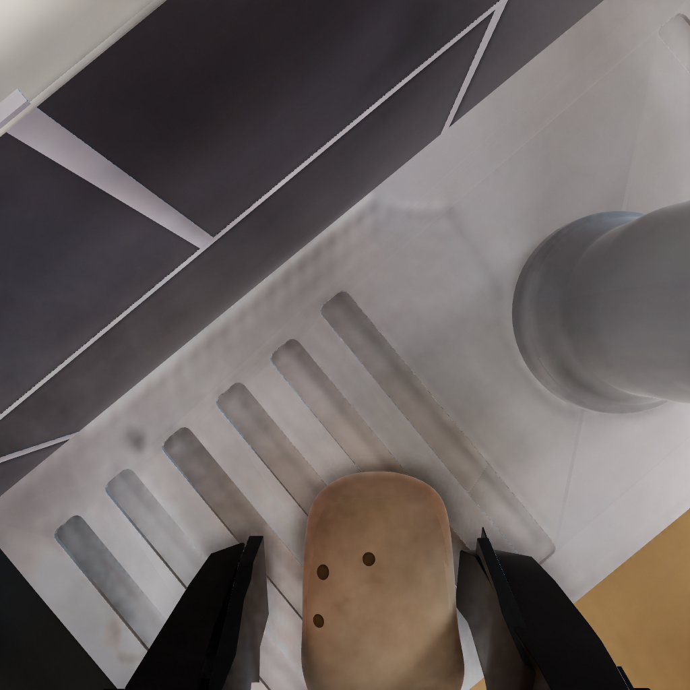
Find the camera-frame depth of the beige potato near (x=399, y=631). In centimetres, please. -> 9.7
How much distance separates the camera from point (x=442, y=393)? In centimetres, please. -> 13.2
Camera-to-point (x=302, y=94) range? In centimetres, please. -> 6.1
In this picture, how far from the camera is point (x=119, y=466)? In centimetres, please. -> 13.2
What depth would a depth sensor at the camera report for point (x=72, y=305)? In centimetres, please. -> 6.6
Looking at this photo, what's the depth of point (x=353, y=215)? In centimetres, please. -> 13.2
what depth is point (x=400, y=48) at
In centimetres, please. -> 7.0
